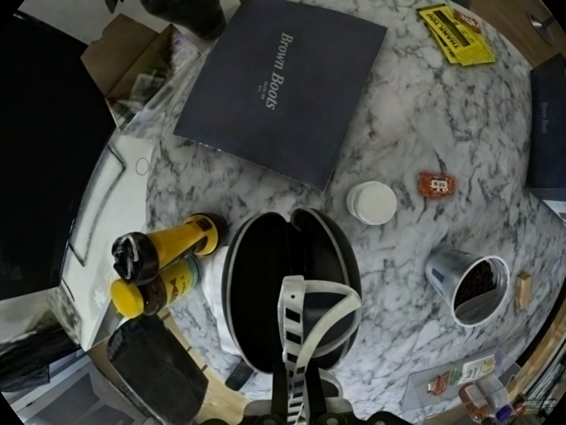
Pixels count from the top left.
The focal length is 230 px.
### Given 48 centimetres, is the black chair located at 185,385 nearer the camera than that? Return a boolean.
false

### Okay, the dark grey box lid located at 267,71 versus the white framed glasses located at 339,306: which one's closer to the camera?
the white framed glasses

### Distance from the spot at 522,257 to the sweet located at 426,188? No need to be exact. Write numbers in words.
thirty centimetres

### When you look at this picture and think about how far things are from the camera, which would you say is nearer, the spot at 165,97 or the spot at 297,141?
the spot at 297,141

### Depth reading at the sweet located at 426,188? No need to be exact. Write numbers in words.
thirty-one centimetres

